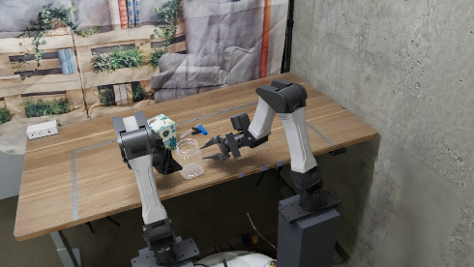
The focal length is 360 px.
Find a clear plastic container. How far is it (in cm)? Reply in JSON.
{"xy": [189, 158], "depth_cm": 133.9}
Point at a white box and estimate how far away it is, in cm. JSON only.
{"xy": [43, 128], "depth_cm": 176.3}
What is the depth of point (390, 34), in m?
1.335
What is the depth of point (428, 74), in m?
1.227
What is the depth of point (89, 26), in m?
1.621
